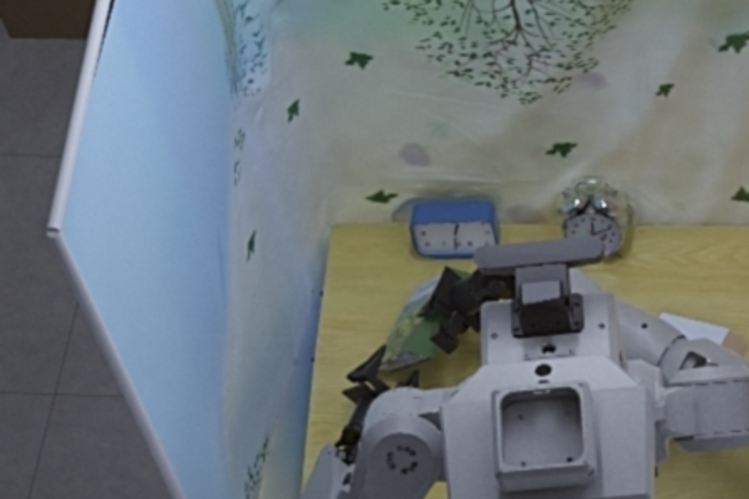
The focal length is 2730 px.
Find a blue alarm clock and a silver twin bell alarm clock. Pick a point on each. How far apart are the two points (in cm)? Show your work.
Blue alarm clock: at (459, 228), depth ≈ 460.6 cm
Silver twin bell alarm clock: at (592, 215), depth ≈ 455.3 cm
Difference in the image plane ≈ 22.5 cm
Depth difference = 460.6 - 455.3 = 5.3 cm
Distance = sqrt(difference in the image plane^2 + depth difference^2) = sqrt(22.5^2 + 5.3^2) = 23.1 cm
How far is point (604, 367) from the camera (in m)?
3.58
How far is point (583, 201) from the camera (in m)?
4.54
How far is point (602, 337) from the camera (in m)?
3.70
